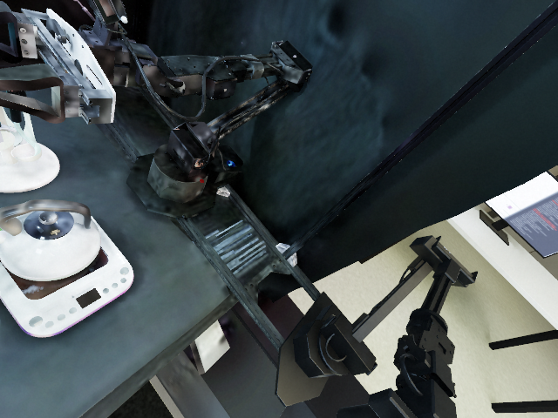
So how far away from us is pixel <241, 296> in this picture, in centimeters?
54.2 centimeters

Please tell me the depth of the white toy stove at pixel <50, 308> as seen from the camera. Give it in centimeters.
36.9 centimeters

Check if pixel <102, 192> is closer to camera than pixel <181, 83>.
no

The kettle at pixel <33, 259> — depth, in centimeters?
35.0 centimeters

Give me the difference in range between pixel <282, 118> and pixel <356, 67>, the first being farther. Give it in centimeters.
17.4 centimeters

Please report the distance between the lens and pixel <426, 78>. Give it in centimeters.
37.5 centimeters

